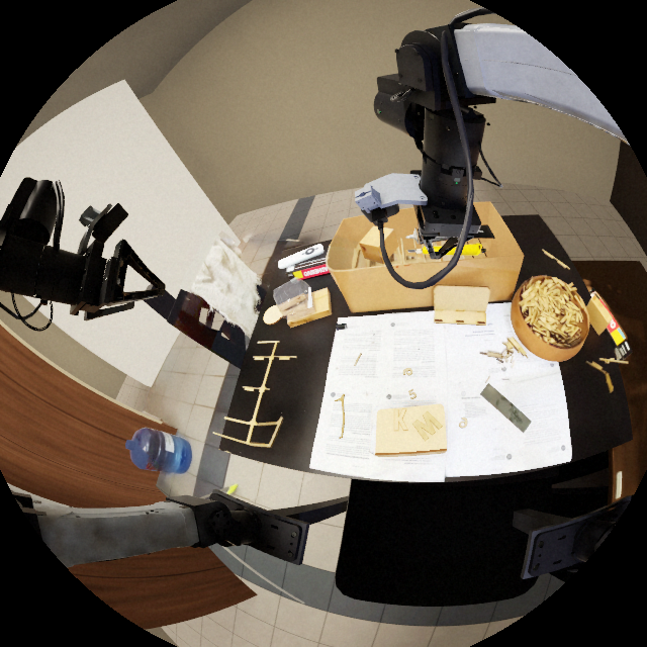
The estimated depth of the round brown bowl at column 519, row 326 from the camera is 307 millimeters.
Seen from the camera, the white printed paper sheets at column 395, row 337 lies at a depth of 427 millimeters.
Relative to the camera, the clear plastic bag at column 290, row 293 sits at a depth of 499 millimeters.
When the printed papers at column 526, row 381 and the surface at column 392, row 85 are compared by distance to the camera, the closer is the surface at column 392, row 85.
